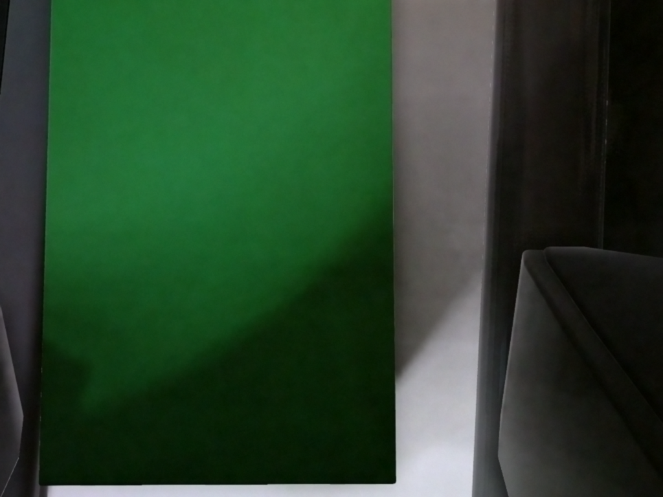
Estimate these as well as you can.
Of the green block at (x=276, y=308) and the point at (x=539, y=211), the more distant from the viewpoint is the point at (x=539, y=211).
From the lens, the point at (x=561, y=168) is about 9 cm away.
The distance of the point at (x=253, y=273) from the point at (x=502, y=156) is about 5 cm.
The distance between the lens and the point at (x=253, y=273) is 6 cm.
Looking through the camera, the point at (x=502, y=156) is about 9 cm away.
